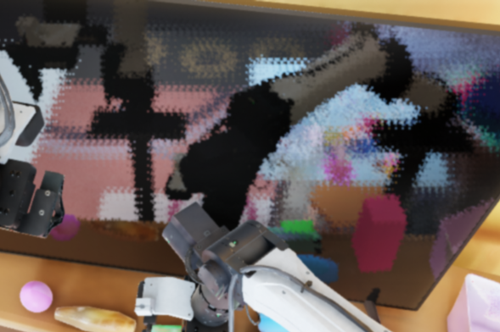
width check, the pink toy ball vs 11 cm: is it wider
Answer yes or no. Answer: No.
Let me know the depth of the elongated toy at (x=112, y=319). In cm, please. Answer: 79.6
Find the depth of the pink toy ball. In cm, please. Answer: 80.0
